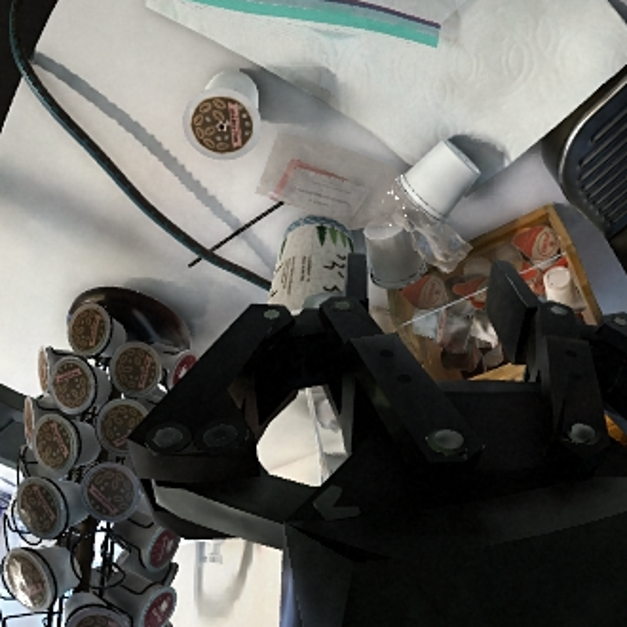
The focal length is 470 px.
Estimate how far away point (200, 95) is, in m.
0.249
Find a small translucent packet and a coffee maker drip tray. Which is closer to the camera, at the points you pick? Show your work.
Small translucent packet: pixel (293, 173), depth: about 33.9 cm
Coffee maker drip tray: pixel (624, 164), depth: about 30.1 cm
Compare the depths: 30.1 < 33.9
Answer: coffee maker drip tray
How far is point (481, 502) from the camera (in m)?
0.069
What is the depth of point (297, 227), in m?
0.368
